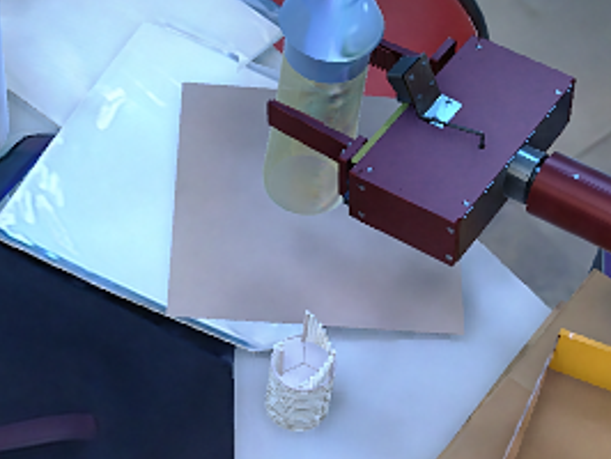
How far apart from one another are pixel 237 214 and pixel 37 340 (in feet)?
0.600

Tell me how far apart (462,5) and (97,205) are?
67.5cm

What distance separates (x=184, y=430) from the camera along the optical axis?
1.140 m

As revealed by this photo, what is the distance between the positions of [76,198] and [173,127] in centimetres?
10.3

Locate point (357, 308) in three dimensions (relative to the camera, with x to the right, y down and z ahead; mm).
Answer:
(38, 58, 1208)

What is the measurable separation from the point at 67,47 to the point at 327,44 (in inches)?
12.53

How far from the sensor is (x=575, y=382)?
1.183m

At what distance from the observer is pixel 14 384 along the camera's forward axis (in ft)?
3.695

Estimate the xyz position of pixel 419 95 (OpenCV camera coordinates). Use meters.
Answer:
(0.076, -0.090, 1.111)

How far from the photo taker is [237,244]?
1.231m

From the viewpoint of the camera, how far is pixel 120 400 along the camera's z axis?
1135 mm

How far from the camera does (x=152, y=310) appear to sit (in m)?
1.198

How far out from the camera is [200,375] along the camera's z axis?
1.170 metres

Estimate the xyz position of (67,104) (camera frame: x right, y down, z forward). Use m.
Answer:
(-0.186, -0.098, 1.307)

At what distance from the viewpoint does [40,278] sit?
120.7 centimetres

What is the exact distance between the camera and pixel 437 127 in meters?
1.112
